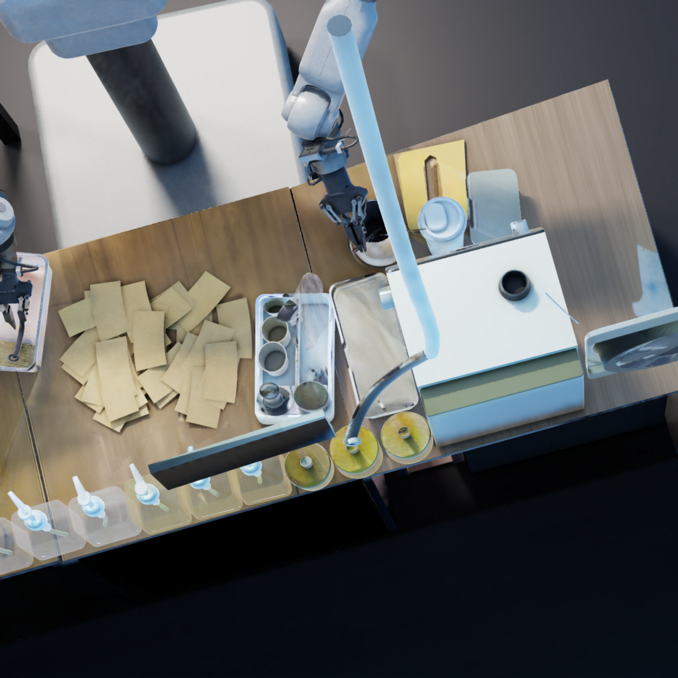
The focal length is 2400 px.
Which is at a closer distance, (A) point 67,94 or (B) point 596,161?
(B) point 596,161

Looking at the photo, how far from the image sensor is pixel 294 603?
17.337 ft

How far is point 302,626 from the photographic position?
5.271 m

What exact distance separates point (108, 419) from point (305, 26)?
4.448 feet

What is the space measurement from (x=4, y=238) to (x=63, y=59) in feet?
3.442

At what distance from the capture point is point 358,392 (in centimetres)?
453.9

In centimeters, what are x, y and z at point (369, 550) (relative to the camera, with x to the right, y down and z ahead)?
(6.8, 46.7, 529.3)

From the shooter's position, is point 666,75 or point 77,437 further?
point 666,75

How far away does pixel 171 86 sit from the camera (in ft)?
16.292

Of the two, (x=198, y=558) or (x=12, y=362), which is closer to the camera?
(x=12, y=362)

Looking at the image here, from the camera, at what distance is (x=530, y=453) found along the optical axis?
524.6 cm

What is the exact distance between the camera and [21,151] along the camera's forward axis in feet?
18.335

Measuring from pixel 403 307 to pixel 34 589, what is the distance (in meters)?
1.450

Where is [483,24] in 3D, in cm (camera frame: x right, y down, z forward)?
(33.4, -72.7, 554.2)

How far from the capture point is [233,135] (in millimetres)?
5272

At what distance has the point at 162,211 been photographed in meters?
5.249

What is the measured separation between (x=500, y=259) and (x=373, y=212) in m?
0.407
